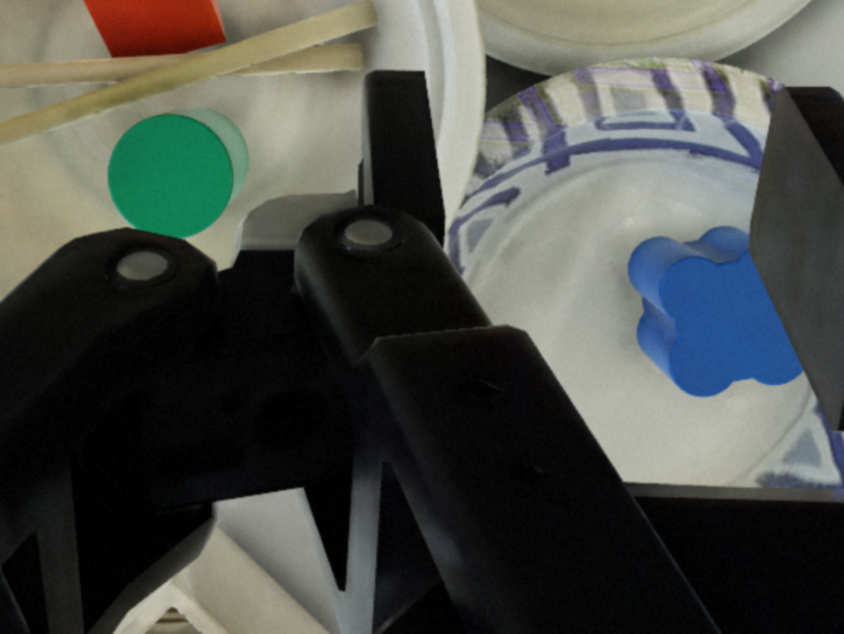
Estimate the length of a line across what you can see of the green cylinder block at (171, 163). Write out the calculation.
Physical size ≈ 2.9 cm
Opposite edges: (133, 125), (221, 213)
Size in pixels = sqrt((221 - 133)^2 + (213 - 125)^2) = 124 px
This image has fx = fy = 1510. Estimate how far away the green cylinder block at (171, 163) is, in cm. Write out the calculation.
Distance from the camera = focal length * physical size / size in pixels = 1510 * 2.9 / 124 = 35.3 cm
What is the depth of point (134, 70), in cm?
37.5
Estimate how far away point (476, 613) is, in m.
0.083
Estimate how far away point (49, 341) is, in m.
0.110
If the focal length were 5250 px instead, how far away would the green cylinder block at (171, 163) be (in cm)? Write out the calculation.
Distance from the camera = focal length * physical size / size in pixels = 5250 * 2.9 / 124 = 122.8 cm
